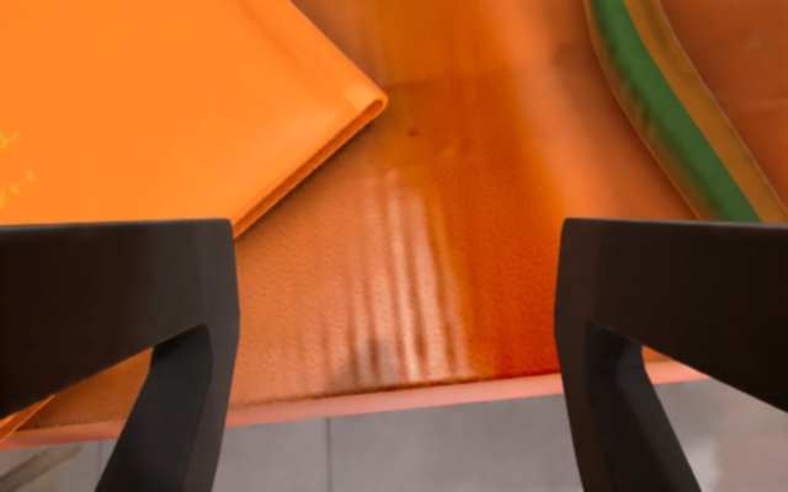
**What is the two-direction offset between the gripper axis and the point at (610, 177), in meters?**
0.041 meters to the right and 0.011 meters down

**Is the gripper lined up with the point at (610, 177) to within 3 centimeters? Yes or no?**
No

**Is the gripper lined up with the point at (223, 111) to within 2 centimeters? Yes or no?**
No

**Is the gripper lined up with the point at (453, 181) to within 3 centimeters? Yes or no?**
Yes

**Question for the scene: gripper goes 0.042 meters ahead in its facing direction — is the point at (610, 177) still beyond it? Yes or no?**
Yes

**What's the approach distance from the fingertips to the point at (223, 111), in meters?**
Roughly 0.075 meters

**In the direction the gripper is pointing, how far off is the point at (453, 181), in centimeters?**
Roughly 7.2 centimeters

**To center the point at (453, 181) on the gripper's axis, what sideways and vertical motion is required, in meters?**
0.012 meters to the right and 0.014 meters down

